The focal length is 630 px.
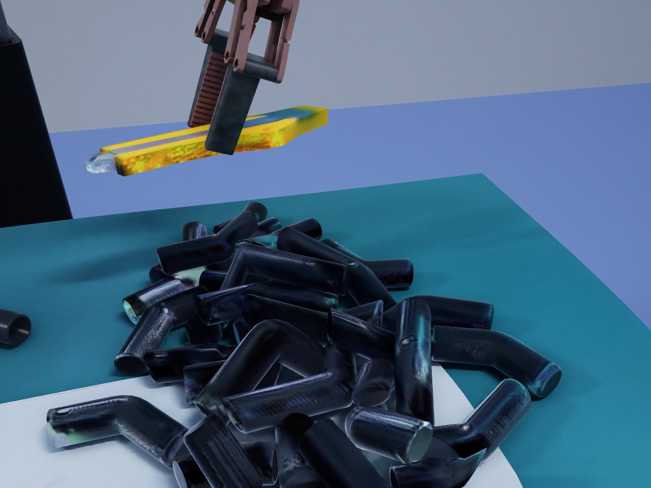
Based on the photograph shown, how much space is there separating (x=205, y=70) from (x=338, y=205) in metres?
0.21

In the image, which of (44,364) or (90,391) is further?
(44,364)

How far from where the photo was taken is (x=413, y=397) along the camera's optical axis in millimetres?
354

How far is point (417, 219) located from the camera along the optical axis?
1.925 ft

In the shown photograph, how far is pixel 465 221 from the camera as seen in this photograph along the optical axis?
57.8cm

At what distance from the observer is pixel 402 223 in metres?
0.58

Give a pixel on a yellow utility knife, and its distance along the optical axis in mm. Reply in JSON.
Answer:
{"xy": [175, 143], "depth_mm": 443}

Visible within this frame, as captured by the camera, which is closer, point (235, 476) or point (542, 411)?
point (235, 476)

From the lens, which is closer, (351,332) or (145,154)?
(351,332)

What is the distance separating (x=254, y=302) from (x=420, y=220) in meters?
0.23

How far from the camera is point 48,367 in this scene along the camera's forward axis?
43.3 cm

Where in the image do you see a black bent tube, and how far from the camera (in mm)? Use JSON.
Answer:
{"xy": [150, 422], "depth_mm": 353}

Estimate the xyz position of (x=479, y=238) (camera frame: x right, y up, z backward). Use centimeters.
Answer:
(13.5, 0.5, -55.3)

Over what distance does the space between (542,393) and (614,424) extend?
1.66 inches

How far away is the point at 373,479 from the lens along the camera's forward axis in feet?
0.99

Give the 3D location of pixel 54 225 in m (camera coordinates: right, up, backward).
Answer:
(-0.261, 0.017, -0.610)

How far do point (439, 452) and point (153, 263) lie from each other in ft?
1.02

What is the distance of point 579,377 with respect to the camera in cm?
40.0

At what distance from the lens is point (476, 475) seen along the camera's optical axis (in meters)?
0.34
